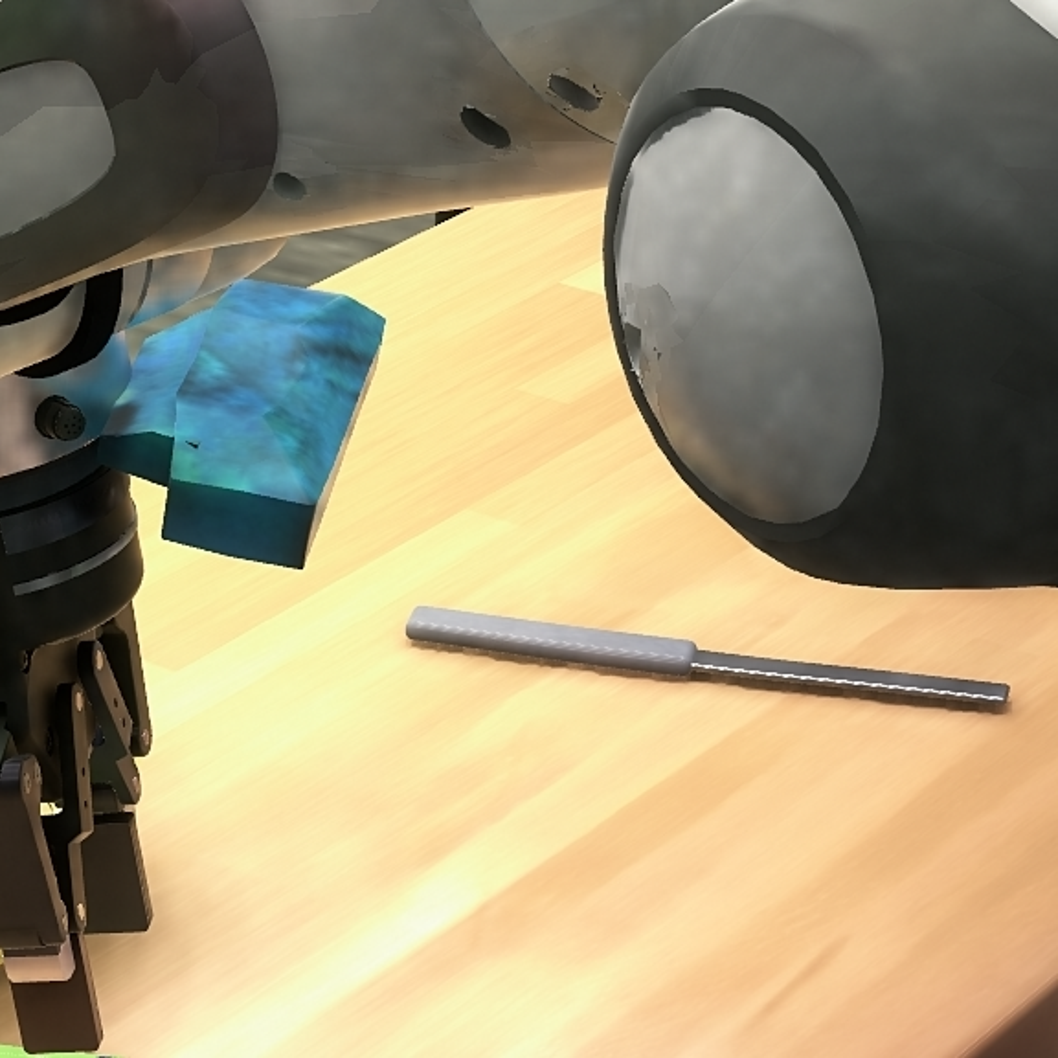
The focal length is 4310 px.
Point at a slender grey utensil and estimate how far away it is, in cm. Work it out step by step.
Position in the image: (623, 643)
Edges: (407, 622), (1006, 700)
Size in pixels = √((1006 − 407)² + (700 − 622)²) = 604 px
Real size ≈ 22.6 cm
Depth = focal length × real size ÷ size in pixels = 4310 × 22.6 ÷ 604 = 161.3 cm
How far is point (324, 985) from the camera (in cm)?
141.8
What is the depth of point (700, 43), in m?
0.68
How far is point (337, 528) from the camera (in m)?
1.75
